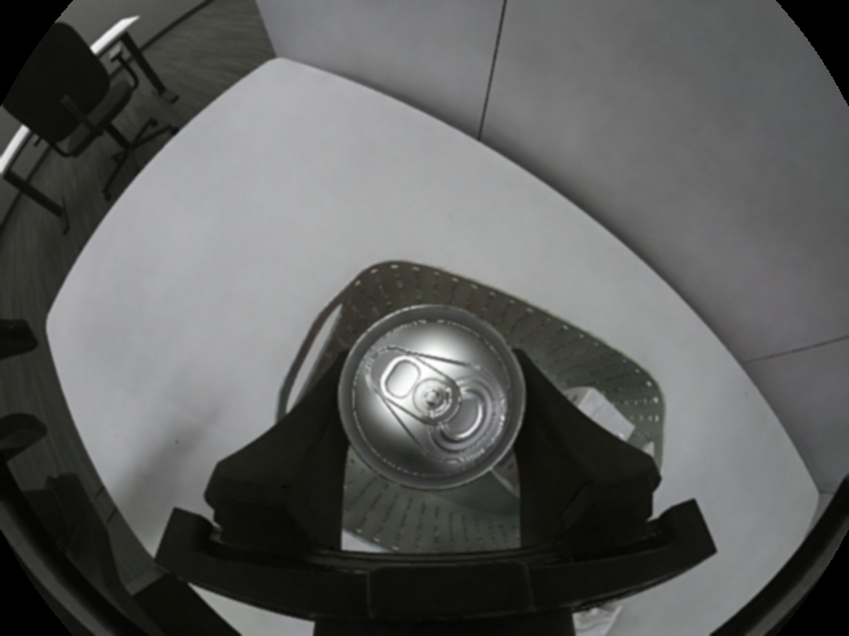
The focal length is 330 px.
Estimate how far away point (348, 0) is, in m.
0.232
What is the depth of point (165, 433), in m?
0.239
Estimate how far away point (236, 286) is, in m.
0.275
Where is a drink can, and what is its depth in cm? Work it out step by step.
Pixel: (422, 431)
Endpoints: (338, 398), (524, 398)
Size in the image = 524 - 338 = 186 px
Real size ≈ 5.4 cm
Distance from the camera = focal length · real size / size in the image = 330 · 5.4 / 186 = 9.6 cm
